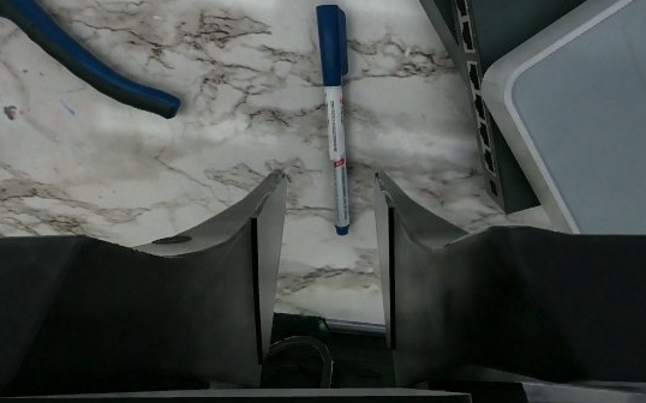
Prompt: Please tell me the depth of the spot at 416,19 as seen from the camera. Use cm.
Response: About 16.0cm

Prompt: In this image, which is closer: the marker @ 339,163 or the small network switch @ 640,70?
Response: The small network switch

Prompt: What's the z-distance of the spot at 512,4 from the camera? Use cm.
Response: About 10.9cm

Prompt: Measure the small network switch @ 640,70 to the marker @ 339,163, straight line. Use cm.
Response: About 14.1cm

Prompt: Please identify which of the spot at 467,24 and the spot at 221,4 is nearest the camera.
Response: The spot at 467,24

